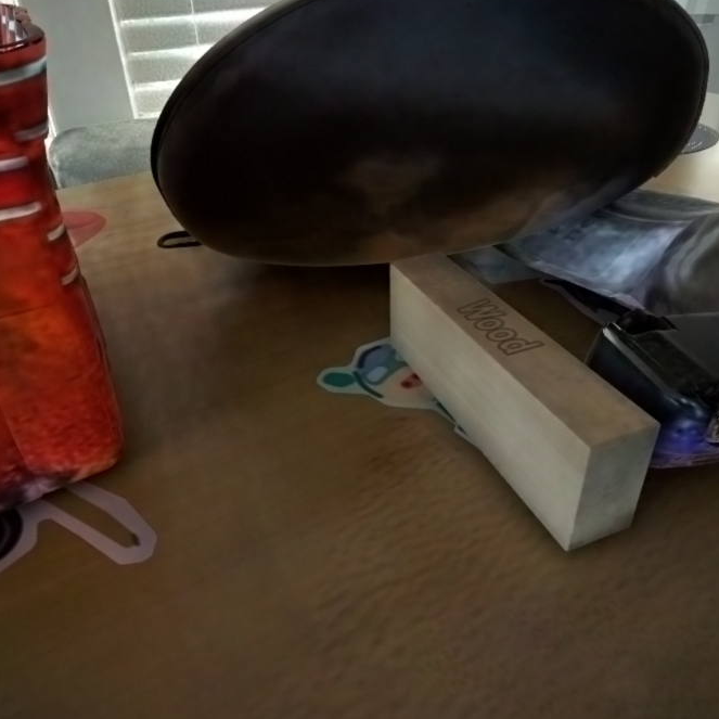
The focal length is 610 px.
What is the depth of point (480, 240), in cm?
17.8
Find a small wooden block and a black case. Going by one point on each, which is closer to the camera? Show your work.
Small wooden block: pixel (576, 427), depth ≈ 10.1 cm
Black case: pixel (596, 73), depth ≈ 14.0 cm
Comparison: 10.1 < 14.0
Closer to the camera: small wooden block
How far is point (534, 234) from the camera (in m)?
0.19
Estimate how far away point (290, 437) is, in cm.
14.1
